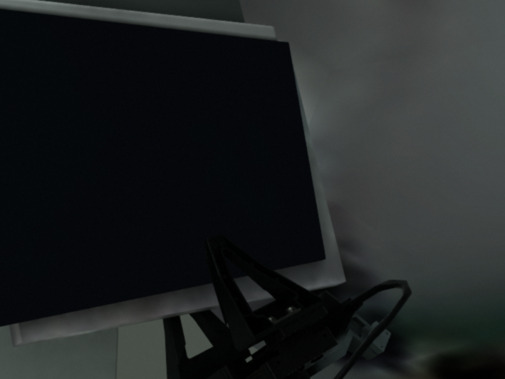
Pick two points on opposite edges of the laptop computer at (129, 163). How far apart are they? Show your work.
Actual size ≈ 22.0 cm
Edge pixels: (100, 7), (159, 318)
Apparent size = √((159 - 100)² + (318 - 7)²) = 317 px
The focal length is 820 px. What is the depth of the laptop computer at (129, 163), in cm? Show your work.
Depth = focal length · actual size / apparent size = 820 · 22.0 / 317 = 56.9 cm
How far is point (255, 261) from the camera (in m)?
0.545
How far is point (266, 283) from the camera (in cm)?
54.1
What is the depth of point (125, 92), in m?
0.570
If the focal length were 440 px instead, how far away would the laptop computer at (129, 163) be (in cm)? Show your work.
Depth = focal length · actual size / apparent size = 440 · 22.0 / 317 = 30.5 cm
